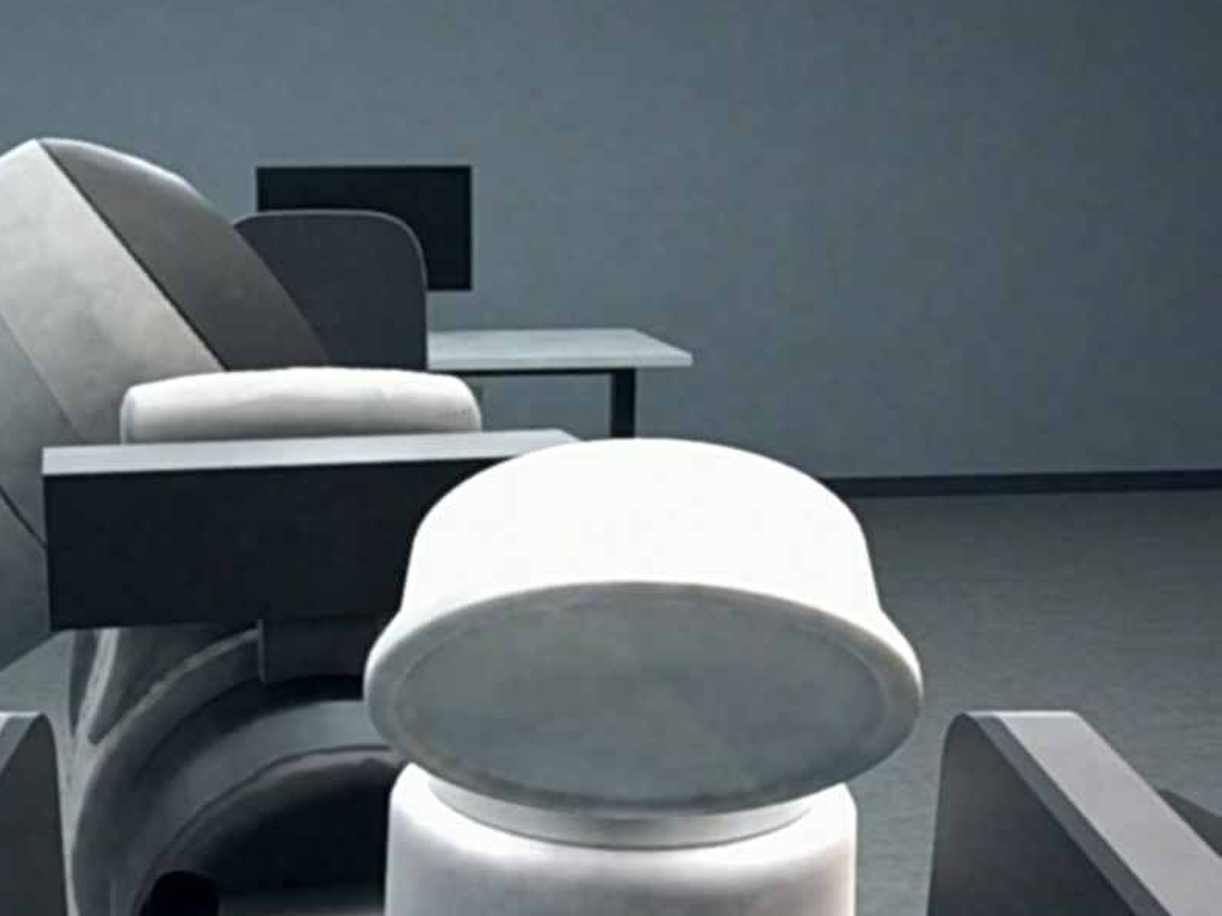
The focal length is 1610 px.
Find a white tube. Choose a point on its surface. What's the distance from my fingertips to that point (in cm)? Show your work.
Where the fingertips would meet: pixel (500, 864), depth ≈ 10.3 cm
White tube: pixel (708, 627), depth ≈ 8.3 cm
Ahead = object depth − fingertip depth = 8.3 − 10.3 = -2.0 cm
Right of the fingertips ≈ 1.0 cm
Down from the fingertips ≈ -1.7 cm
Total distance = √(ahead² + right² + down²) = √((-2.0)² + 1.0² + (-1.7)²) = 2.8 cm
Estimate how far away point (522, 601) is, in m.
0.081
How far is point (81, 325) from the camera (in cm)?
31.8
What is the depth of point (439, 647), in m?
0.087
